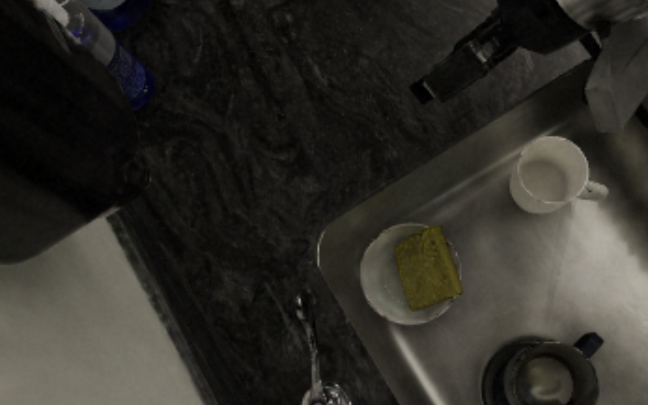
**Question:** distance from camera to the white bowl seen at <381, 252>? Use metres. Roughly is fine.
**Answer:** 0.81 meters

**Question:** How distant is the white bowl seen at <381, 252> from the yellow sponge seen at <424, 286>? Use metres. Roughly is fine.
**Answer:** 0.07 meters

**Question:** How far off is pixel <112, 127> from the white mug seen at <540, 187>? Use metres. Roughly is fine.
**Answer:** 0.59 meters

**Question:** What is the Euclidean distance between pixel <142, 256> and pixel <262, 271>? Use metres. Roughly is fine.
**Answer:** 0.13 meters

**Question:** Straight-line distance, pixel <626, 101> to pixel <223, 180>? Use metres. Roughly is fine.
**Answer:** 0.42 meters

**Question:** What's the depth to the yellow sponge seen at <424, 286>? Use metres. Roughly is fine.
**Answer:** 0.77 meters

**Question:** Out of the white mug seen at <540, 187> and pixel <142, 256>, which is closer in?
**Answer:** pixel <142, 256>

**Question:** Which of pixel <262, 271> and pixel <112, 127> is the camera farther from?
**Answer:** pixel <262, 271>

